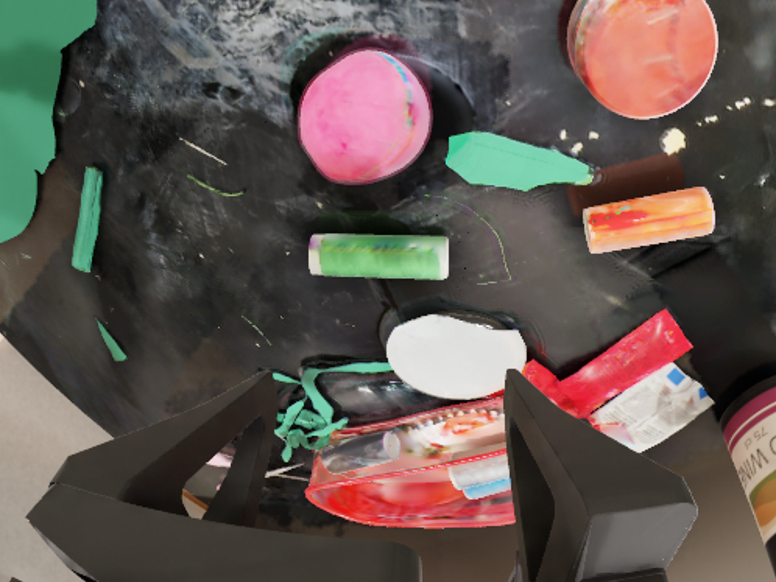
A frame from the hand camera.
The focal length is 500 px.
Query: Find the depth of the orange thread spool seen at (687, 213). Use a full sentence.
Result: The range from the camera to the orange thread spool seen at (687, 213) is 17.4 centimeters.
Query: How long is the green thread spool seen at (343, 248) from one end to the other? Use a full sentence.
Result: The estimate for the length of the green thread spool seen at (343, 248) is 5.5 centimeters.
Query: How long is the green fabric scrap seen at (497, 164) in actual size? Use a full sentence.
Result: The longest measurement of the green fabric scrap seen at (497, 164) is around 5.7 centimeters.
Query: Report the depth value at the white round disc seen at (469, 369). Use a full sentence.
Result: Along the camera's viewing axis, the white round disc seen at (469, 369) is 24.3 centimeters out.
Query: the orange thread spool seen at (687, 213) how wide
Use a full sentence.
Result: From the image, the width of the orange thread spool seen at (687, 213) is estimated at 1.9 centimeters.
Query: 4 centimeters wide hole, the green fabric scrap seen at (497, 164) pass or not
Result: Yes
